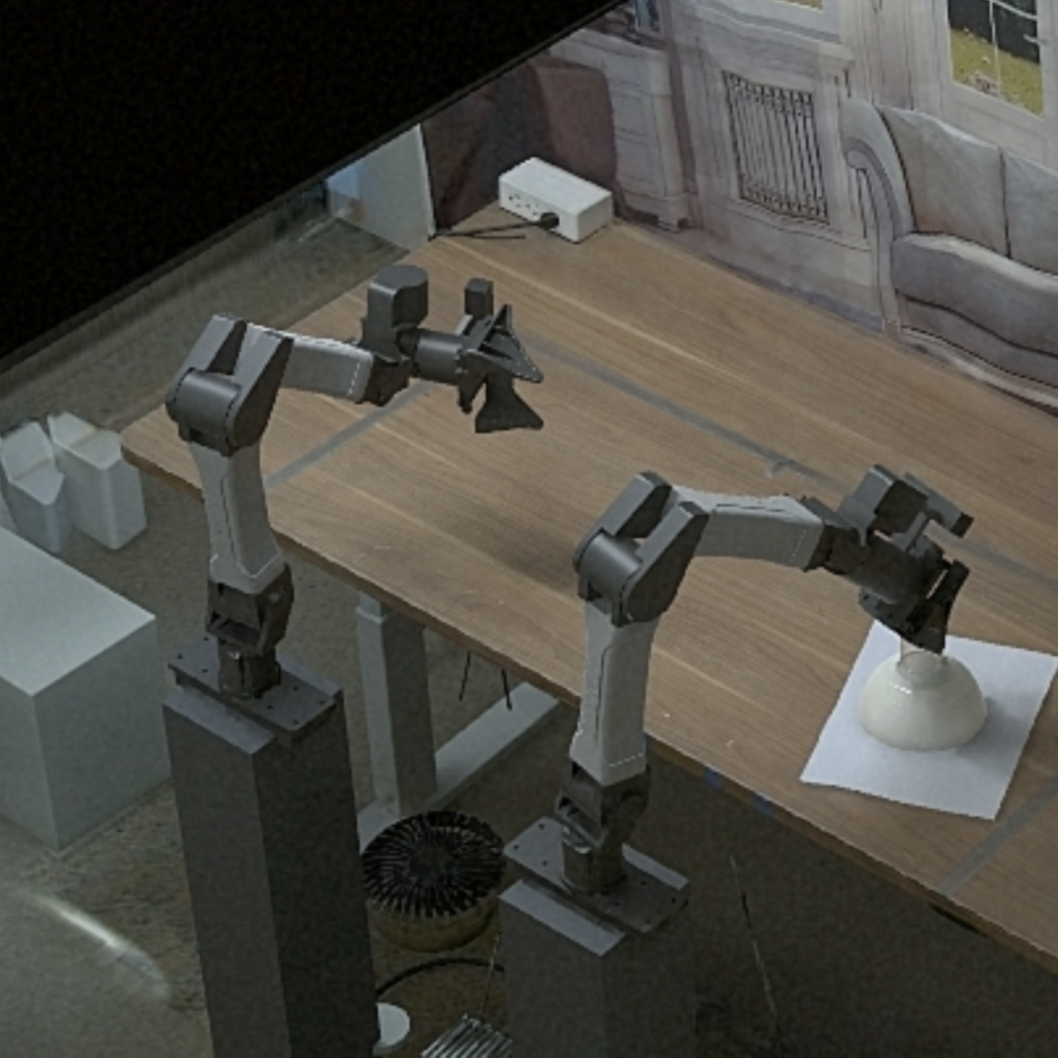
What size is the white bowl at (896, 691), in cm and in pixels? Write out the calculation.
Actual span ≈ 13.6 cm
Edges: (858, 703), (983, 703)
Apparent span = 983 − 858 = 125 px
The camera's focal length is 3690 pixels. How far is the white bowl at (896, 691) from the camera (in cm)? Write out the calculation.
Distance from the camera = focal length × actual span ÷ apparent span = 3690 × 13.6 ÷ 125 = 401.5 cm
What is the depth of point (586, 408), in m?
4.484
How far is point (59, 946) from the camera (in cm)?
497.8
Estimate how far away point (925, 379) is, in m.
4.526
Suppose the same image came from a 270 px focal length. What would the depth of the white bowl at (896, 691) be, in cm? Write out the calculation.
Distance from the camera = focal length × actual span ÷ apparent span = 270 × 13.6 ÷ 125 = 29.4 cm
